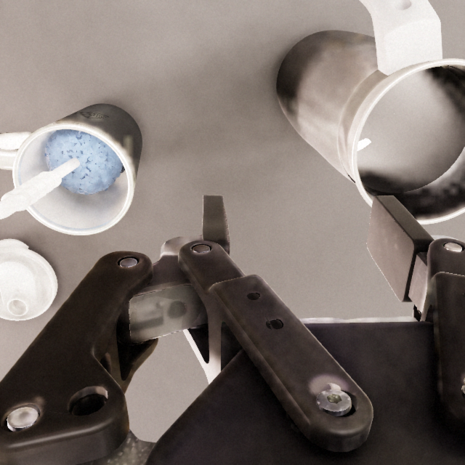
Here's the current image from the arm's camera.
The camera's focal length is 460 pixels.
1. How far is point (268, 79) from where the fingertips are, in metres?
About 0.290 m
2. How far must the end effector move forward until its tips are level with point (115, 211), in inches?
About 6.9 in
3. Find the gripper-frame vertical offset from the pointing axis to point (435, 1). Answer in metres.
0.067 m up
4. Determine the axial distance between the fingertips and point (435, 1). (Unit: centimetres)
About 29.1 cm
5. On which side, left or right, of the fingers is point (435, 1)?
Right
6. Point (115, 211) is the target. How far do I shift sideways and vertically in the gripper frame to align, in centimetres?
10.5 cm left, then 7.7 cm down
